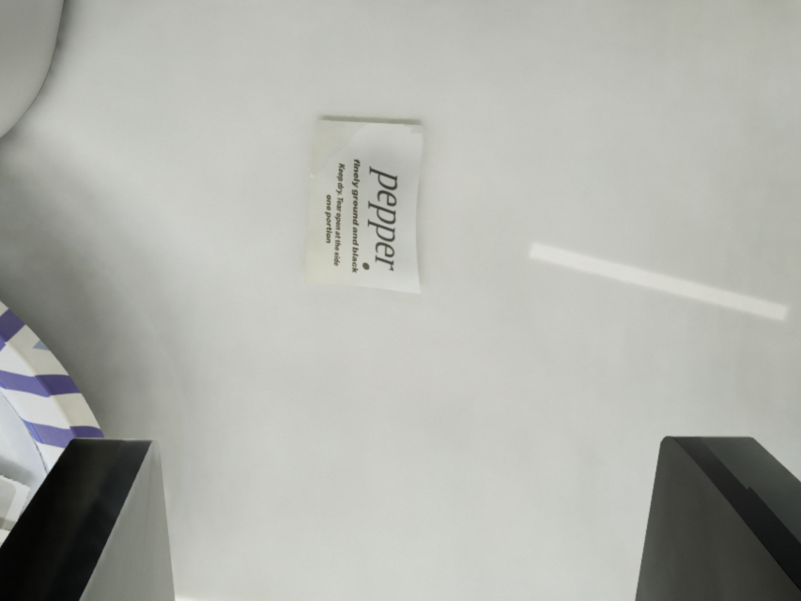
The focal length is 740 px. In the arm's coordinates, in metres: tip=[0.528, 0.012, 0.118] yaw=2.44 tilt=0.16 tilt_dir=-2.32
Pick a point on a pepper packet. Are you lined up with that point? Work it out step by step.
Pepper packet: at (364, 173)
Going straight down, the gripper lands at: (365, 304)
Gap right in the image ≈ 0.000 m
Gap up in the image ≈ 0.031 m
Image right, in the arm's axes = (cos(yaw), sin(yaw)) = (cos(2.44), sin(2.44)) = (-0.764, 0.645)
Image up, in the arm's axes = (-sin(yaw), cos(yaw)) = (-0.645, -0.764)
Move = gap right × image right + gap up × image up = 0.000 × (-0.764, 0.645) + 0.031 × (-0.645, -0.764) = (-0.020, -0.024) m
New position = tip + move = (0.528, 0.012) + (-0.020, -0.024) = (0.508, -0.012) m
Distance to move = √((-0.020)² + (-0.024)²) = 0.031 m
Lined up (within 0.02 m)? 0.031 ≥ 0.02, so no
